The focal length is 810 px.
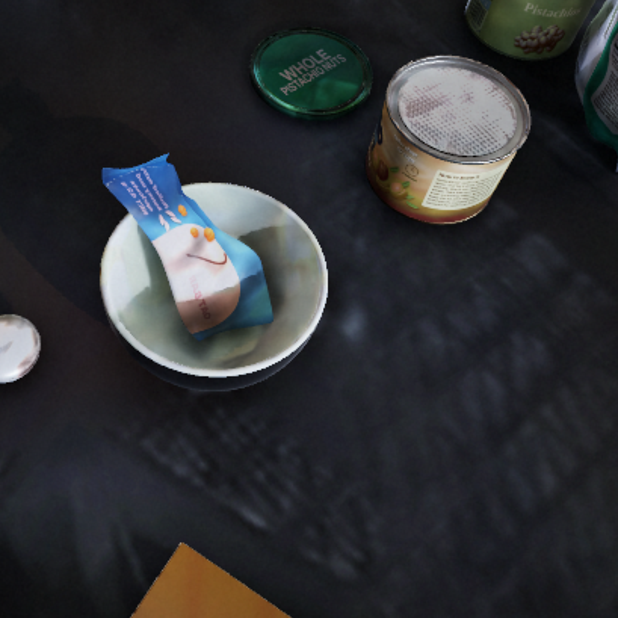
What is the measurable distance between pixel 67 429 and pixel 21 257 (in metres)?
0.114

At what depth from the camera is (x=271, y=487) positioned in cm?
42.1

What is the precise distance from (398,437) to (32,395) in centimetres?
19.9

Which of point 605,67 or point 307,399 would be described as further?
point 605,67

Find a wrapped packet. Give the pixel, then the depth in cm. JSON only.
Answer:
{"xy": [225, 274], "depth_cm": 42.9}

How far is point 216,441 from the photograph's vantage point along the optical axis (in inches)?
16.87

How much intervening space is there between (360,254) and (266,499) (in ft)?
0.545

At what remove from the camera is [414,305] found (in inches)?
19.39

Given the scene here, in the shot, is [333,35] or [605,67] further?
[333,35]

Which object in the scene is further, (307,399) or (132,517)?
(307,399)

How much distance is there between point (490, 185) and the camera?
0.505 meters

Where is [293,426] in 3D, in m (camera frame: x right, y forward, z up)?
(-0.009, 0.440, -0.064)

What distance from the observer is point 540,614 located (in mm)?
414

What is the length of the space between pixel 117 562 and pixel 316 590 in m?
0.098

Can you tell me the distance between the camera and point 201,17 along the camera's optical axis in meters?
0.591

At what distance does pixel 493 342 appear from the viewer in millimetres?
489

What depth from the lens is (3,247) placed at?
46.6 centimetres

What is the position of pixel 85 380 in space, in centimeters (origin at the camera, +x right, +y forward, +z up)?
(-12.2, 43.3, -3.9)
